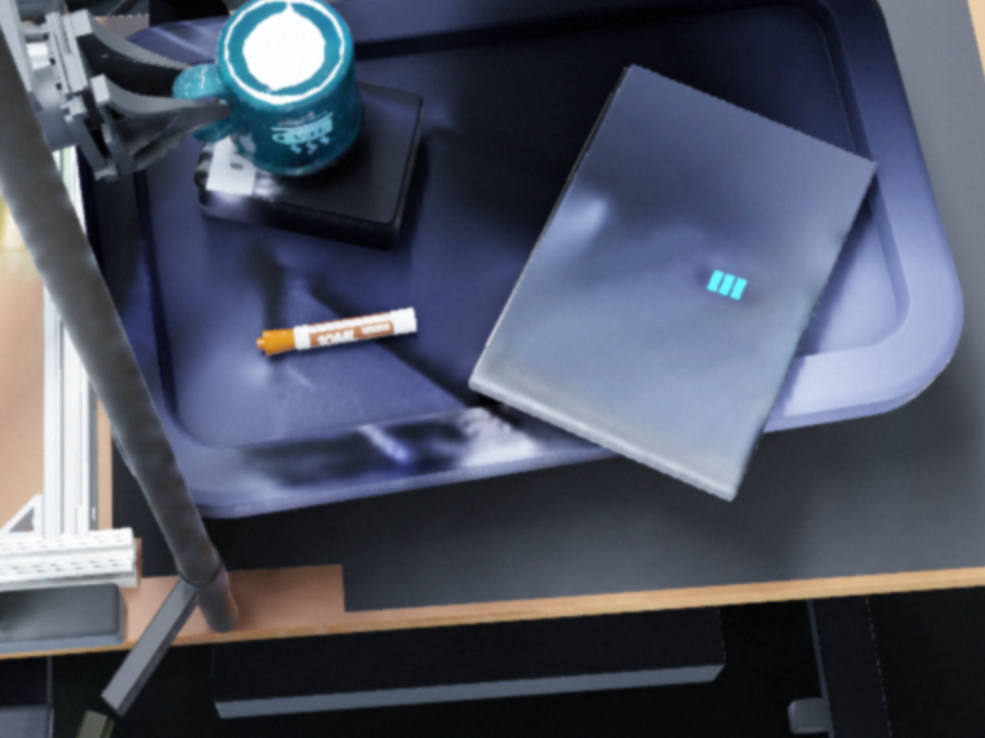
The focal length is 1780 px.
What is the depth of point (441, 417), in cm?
131.8
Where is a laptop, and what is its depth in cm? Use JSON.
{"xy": [664, 319], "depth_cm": 133.2}
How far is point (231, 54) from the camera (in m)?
1.23
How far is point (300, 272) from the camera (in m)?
1.37
